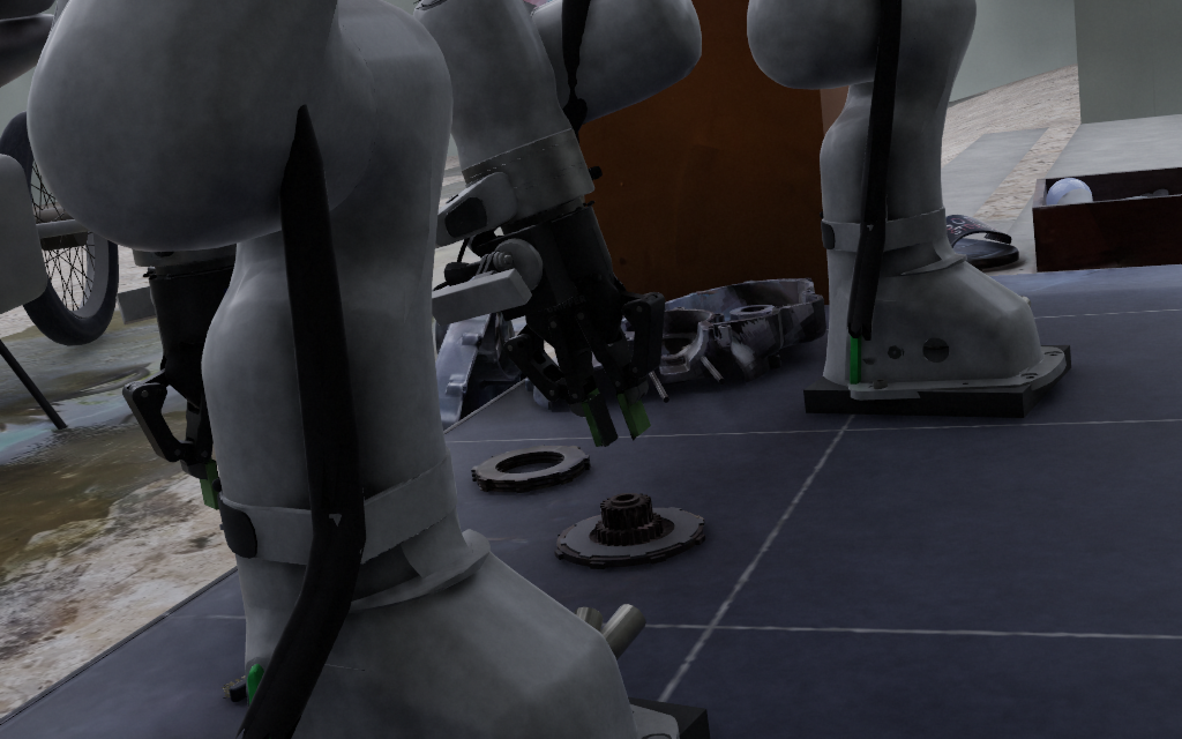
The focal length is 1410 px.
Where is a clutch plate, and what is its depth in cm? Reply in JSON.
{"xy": [569, 462], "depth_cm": 122.7}
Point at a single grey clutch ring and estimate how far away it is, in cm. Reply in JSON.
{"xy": [575, 538], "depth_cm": 104.3}
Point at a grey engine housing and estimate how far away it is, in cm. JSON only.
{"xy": [757, 307], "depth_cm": 164.3}
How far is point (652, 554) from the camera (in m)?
0.993
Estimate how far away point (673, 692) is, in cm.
79.3
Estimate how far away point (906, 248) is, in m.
1.274
